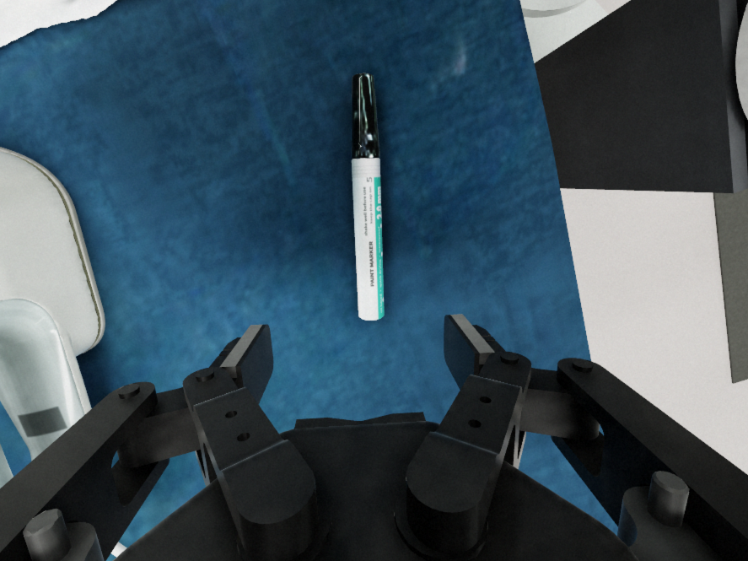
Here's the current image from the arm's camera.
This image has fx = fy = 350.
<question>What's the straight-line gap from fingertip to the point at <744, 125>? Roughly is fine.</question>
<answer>about 27 cm</answer>
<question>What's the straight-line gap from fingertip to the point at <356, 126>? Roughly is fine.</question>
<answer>about 11 cm</answer>
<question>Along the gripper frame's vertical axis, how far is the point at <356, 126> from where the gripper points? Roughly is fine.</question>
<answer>up by 10 cm</answer>
